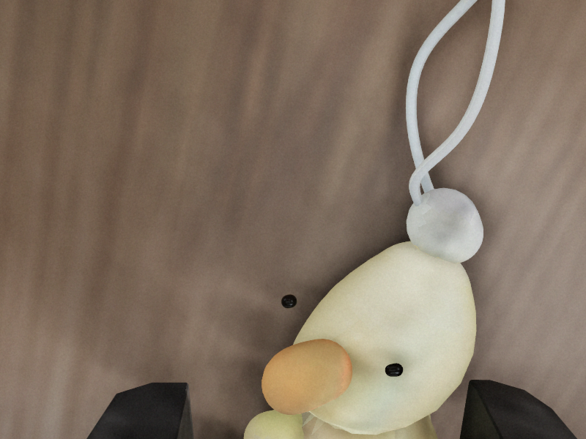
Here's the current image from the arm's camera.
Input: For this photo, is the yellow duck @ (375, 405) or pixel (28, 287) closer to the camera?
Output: the yellow duck @ (375, 405)
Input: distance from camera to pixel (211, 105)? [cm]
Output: 11.4 cm
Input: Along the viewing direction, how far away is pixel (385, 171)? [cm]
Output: 11.8 cm
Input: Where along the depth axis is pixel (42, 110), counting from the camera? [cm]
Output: 11.5 cm
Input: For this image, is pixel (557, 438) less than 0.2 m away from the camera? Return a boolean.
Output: true
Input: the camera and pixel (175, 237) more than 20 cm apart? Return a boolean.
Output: false
